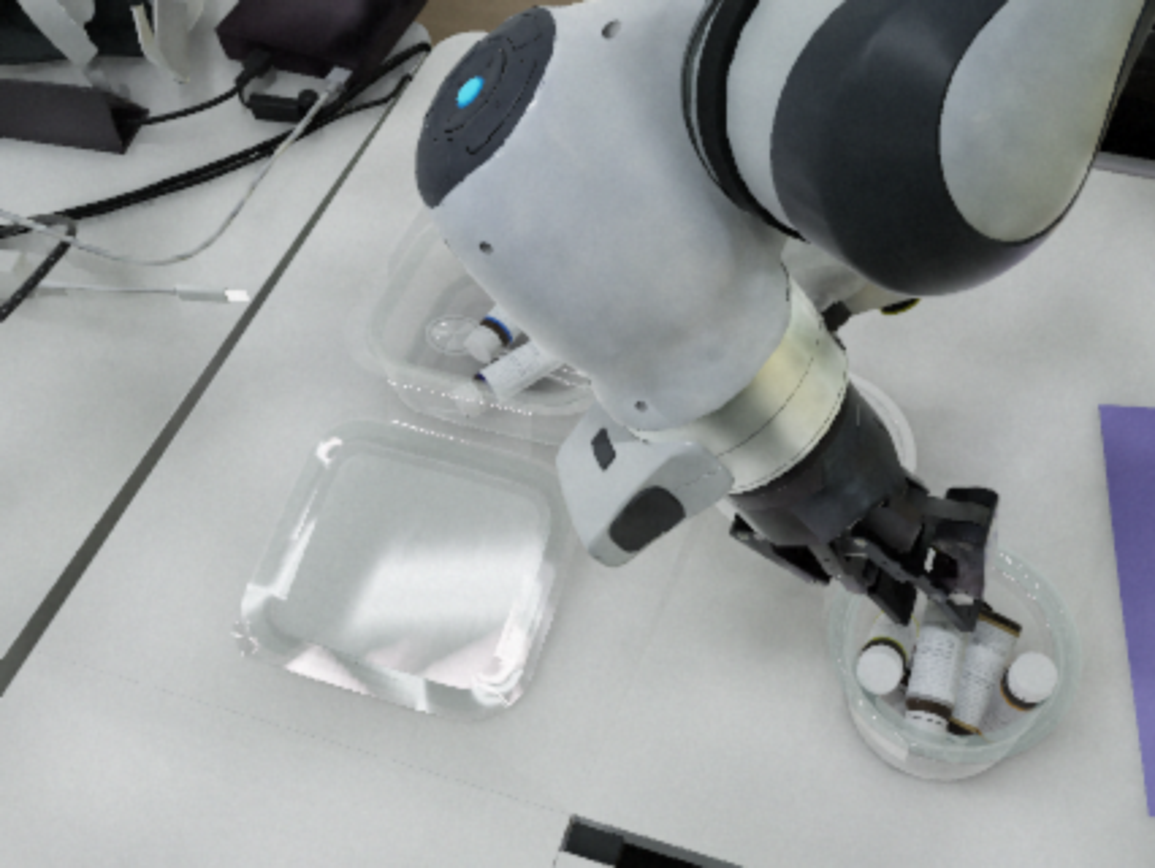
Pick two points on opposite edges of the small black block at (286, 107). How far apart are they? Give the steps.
Real span ≈ 5.1 cm
Opposite edges: (249, 109), (311, 106)
Span in the image = √((311 - 249)² + (109 - 106)²) = 62 px
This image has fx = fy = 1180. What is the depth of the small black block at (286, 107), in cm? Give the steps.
Distance from the camera = focal length · real span / span in the image = 1180 · 5.1 / 62 = 97.1 cm
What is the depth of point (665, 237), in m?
0.382
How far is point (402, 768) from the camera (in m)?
0.632
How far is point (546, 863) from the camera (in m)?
0.602
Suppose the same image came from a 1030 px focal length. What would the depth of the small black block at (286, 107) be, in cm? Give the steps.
Distance from the camera = focal length · real span / span in the image = 1030 · 5.1 / 62 = 84.7 cm
